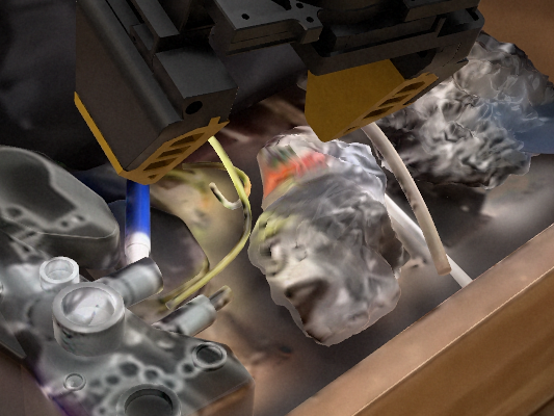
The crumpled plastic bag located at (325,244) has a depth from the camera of 711 mm.
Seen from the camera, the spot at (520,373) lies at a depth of 715 mm.
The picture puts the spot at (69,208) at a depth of 702 mm.
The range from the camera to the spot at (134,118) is 524 mm.
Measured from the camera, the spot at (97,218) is 698 mm away.
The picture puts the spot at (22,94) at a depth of 759 mm.
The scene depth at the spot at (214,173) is 805 mm.
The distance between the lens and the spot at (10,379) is 670 mm.
